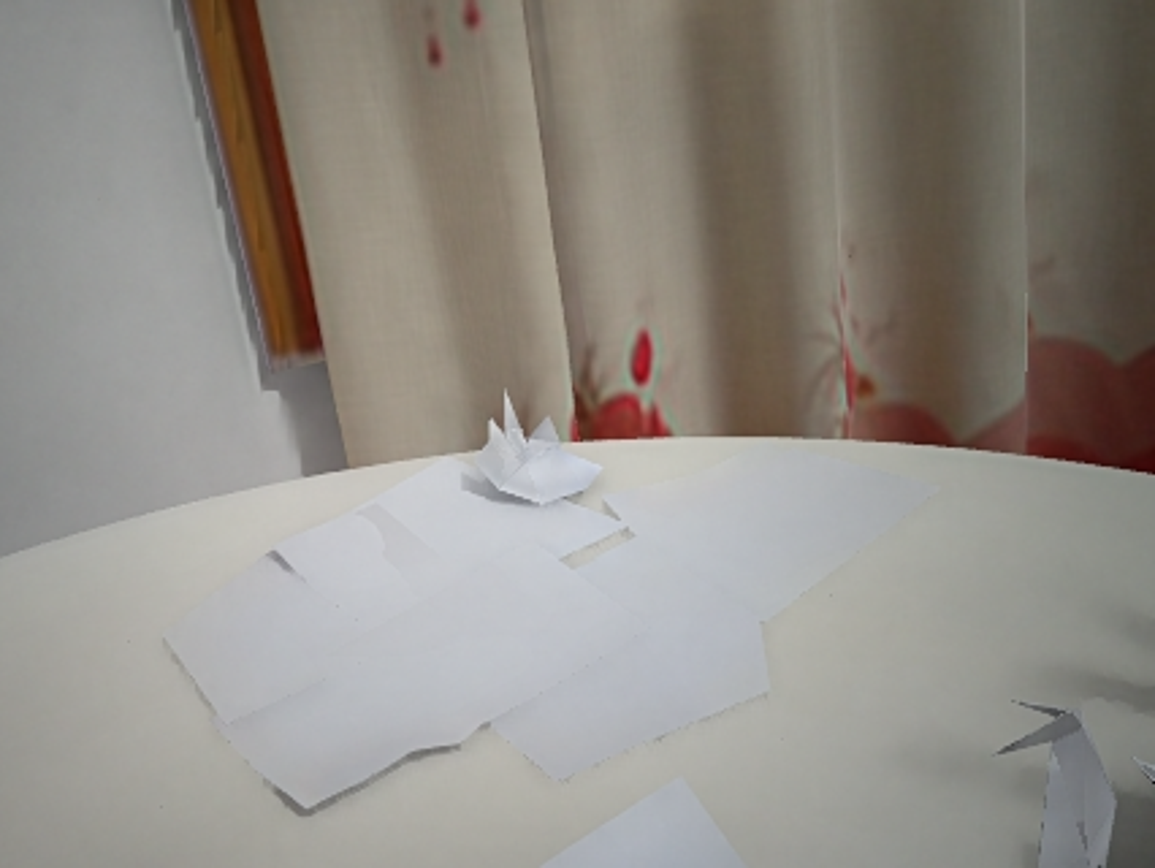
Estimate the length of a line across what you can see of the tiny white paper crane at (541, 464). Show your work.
Physical span ≈ 4.9 cm
Opposite edges: (491, 433), (582, 490)
Span in pixels = sqrt((582 - 491)^2 + (490 - 433)^2) = 107 px
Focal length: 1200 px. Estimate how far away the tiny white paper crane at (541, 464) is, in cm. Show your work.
Depth = focal length * physical span / span in pixels = 1200 * 4.9 / 107 = 55.0 cm
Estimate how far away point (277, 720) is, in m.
0.391
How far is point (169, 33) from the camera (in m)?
0.806
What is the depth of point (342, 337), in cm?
84.5
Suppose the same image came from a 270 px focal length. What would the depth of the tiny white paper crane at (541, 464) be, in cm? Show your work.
Depth = focal length * physical span / span in pixels = 270 * 4.9 / 107 = 12.4 cm
